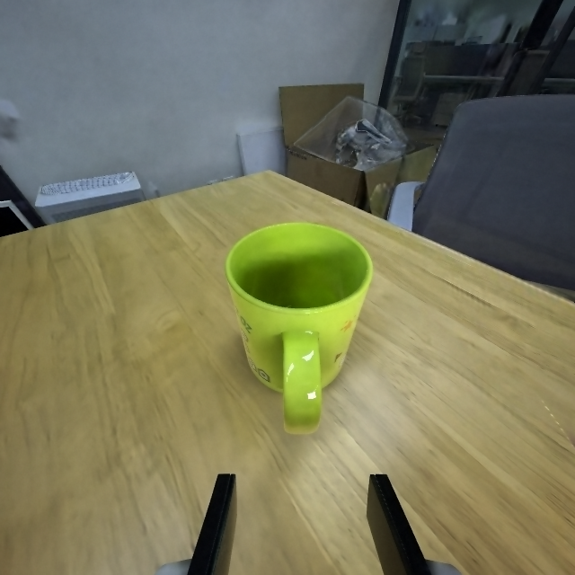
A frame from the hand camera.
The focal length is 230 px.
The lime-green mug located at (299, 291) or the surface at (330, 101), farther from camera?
The surface at (330, 101).
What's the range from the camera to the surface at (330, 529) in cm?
12.3 cm.
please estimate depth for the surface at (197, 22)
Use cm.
101.4 cm.
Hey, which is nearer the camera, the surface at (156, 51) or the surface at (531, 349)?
The surface at (531, 349).
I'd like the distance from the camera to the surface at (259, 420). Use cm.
16.1 cm.
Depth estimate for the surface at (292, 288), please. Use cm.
20.8 cm.
